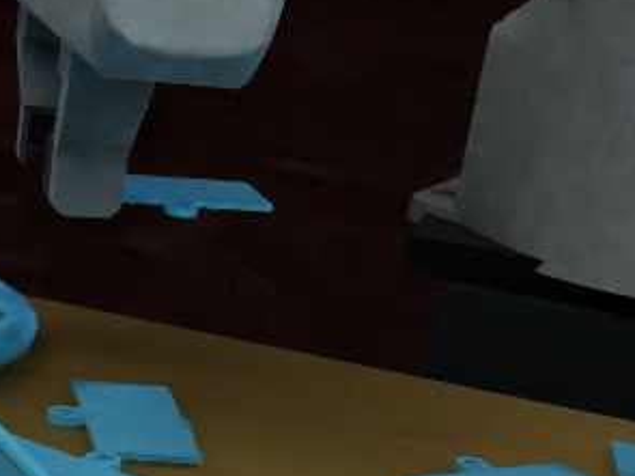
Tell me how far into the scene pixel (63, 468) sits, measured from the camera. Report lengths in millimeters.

around 430 millimeters

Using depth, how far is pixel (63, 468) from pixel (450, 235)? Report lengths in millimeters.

around 297 millimeters

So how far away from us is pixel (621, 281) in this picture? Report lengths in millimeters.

around 671 millimeters

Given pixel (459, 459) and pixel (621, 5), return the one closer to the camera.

pixel (459, 459)

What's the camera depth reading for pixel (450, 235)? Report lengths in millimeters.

around 700 millimeters

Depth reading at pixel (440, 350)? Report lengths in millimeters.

around 687 millimeters

